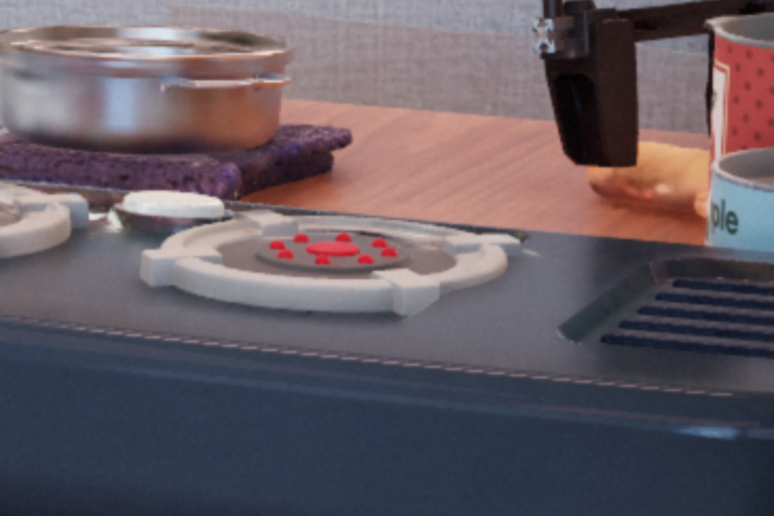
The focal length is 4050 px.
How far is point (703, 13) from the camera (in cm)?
125.9
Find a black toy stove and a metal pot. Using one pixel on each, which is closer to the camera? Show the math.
Black toy stove: at (254, 318), depth ≈ 89.8 cm
Metal pot: at (104, 85), depth ≈ 124.0 cm
Comparison: 89.8 < 124.0
Answer: black toy stove
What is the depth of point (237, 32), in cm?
131.8
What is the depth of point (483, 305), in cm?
91.5
